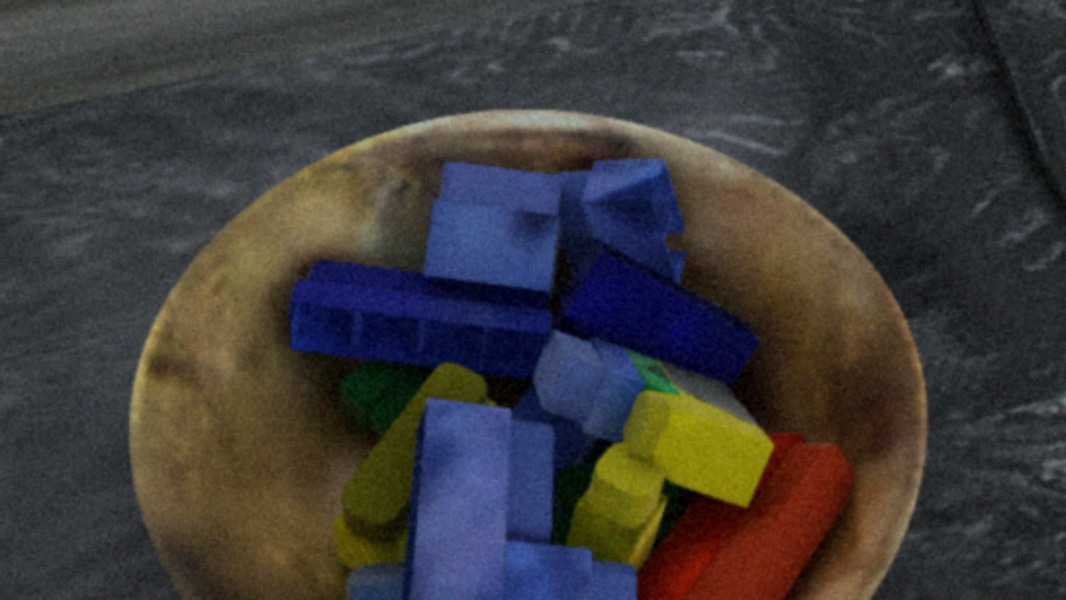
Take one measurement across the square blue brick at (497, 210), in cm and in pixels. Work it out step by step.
True size ≈ 5.8 cm
Opposite edges: (487, 284), (503, 169)
Size in the image = √((503 − 487)² + (284 − 169)²) = 116 px
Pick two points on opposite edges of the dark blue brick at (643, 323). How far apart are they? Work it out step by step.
True size ≈ 9.8 cm
Opposite edges: (570, 282), (736, 376)
Size in the image = √((736 − 570)² + (376 − 282)²) = 191 px
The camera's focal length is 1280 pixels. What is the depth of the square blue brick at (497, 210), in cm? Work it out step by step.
Distance from the camera = focal length × true size ÷ size in the image = 1280 × 5.8 ÷ 116 = 64.0 cm
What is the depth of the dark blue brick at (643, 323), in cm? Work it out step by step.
Distance from the camera = focal length × true size ÷ size in the image = 1280 × 9.8 ÷ 191 = 65.7 cm
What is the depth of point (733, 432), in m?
0.56
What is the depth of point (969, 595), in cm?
64.2
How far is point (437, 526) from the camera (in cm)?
53.8
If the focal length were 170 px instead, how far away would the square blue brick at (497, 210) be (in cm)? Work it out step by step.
Distance from the camera = focal length × true size ÷ size in the image = 170 × 5.8 ÷ 116 = 8.5 cm
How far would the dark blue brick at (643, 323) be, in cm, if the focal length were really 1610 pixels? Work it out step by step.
Distance from the camera = focal length × true size ÷ size in the image = 1610 × 9.8 ÷ 191 = 82.6 cm
